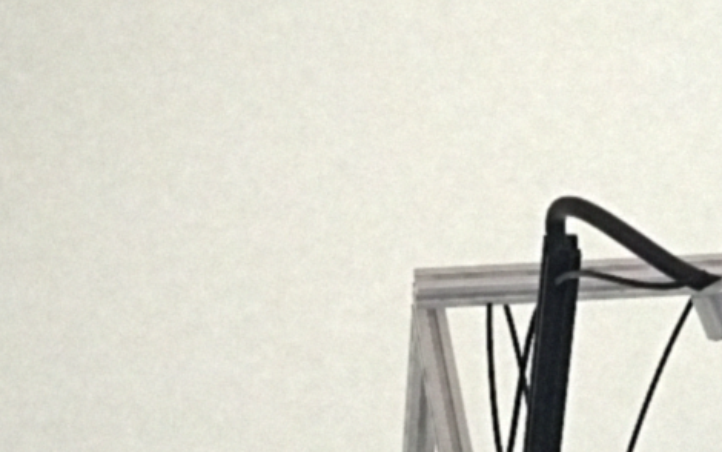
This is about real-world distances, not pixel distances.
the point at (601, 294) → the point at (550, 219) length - 0.3 metres.
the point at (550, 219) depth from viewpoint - 2.1 metres.
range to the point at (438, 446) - 2.3 metres.
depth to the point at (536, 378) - 2.1 metres.
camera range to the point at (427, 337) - 2.3 metres.
